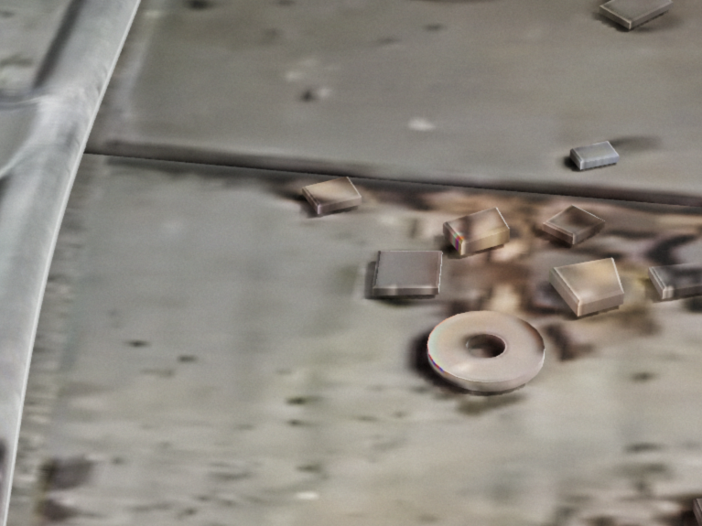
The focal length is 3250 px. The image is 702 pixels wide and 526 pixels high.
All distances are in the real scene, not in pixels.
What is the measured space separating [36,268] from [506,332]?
0.242ft

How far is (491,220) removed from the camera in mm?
521

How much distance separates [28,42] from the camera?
1.845ft

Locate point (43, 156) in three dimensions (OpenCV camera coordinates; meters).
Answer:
(-0.050, -0.017, 0.530)

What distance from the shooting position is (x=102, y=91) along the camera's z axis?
555mm

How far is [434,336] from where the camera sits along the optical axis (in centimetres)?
49.8

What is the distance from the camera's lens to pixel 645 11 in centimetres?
57.6

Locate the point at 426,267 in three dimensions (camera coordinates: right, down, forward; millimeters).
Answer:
(12, 1, 513)

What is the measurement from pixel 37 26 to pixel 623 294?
4.83 inches

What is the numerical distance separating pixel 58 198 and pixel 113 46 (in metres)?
0.047

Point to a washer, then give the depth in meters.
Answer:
(511,335), 0.499 meters

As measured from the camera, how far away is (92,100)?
0.548 m

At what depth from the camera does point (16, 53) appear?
55.9 centimetres

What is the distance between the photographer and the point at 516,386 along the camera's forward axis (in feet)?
1.612

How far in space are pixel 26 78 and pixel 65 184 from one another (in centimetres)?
3.2
